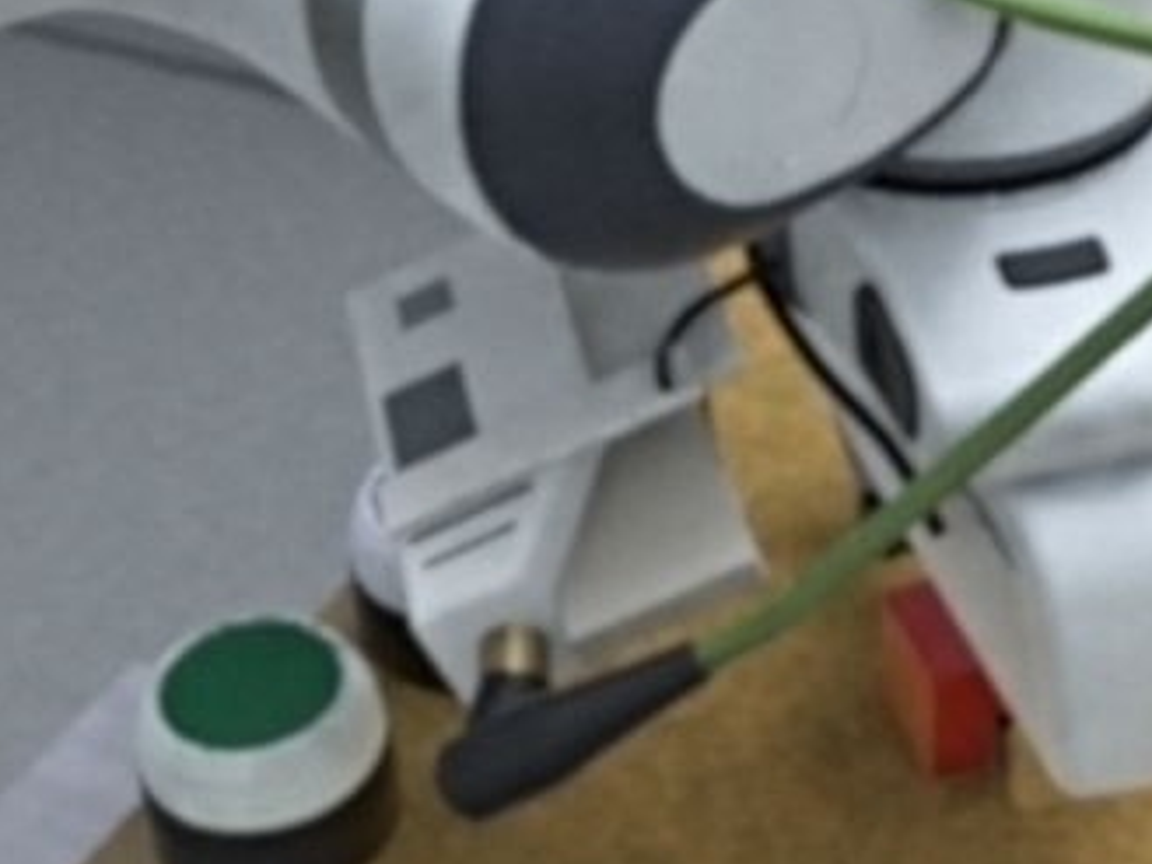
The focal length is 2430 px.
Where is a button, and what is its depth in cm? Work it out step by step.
Position in the image: (320, 792)
Edge pixels: (140, 793), (395, 730)
Apparent size = √((395 - 140)² + (793 - 730)²) = 263 px
True size ≈ 6.3 cm
Depth = focal length × true size / apparent size = 2430 × 6.3 / 263 = 58.2 cm
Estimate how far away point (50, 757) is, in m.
1.207
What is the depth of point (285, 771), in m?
0.564
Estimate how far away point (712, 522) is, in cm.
44.2
